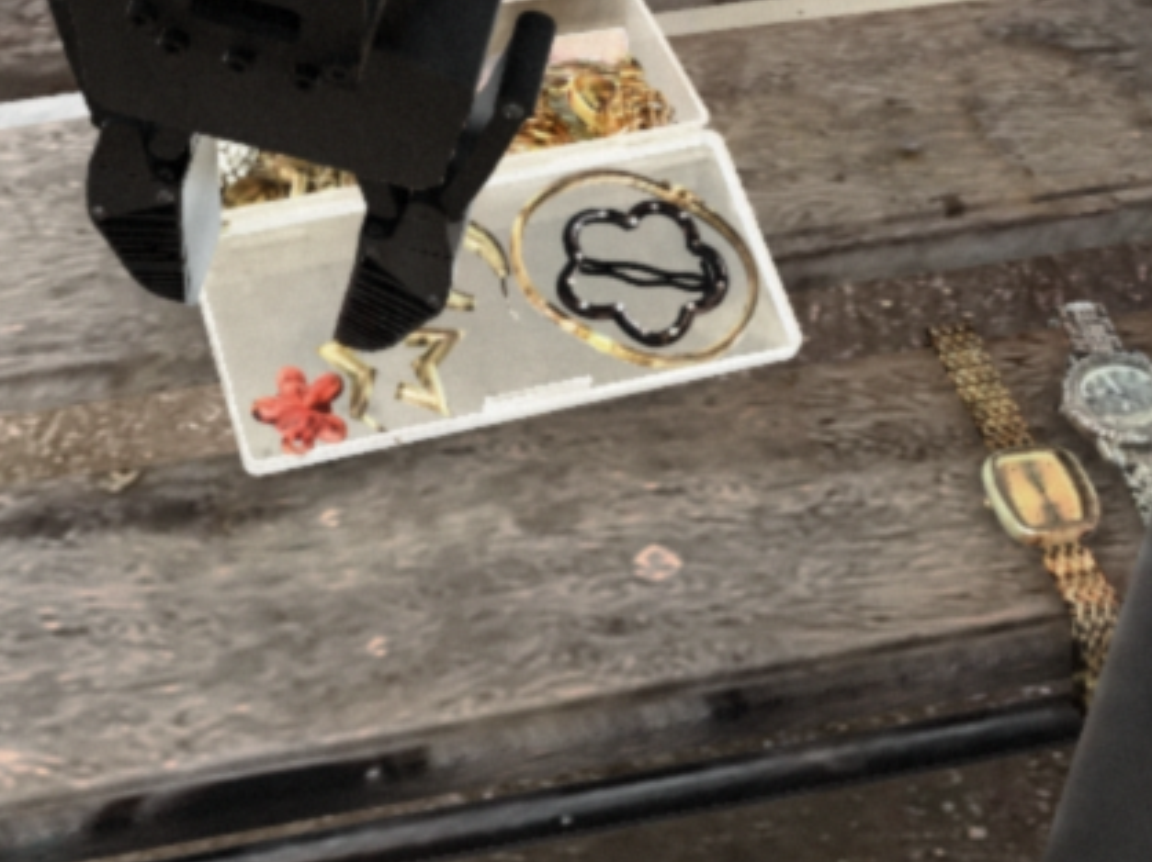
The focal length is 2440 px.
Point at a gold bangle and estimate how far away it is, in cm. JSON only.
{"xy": [671, 194], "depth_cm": 67.4}
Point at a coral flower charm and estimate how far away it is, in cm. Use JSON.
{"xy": [296, 408], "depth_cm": 62.3}
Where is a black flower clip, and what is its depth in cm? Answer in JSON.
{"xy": [582, 218], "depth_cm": 66.6}
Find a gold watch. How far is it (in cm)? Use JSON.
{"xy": [1026, 494], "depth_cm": 62.0}
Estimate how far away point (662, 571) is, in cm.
60.3
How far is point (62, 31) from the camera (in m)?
0.510
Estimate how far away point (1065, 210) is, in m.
0.715
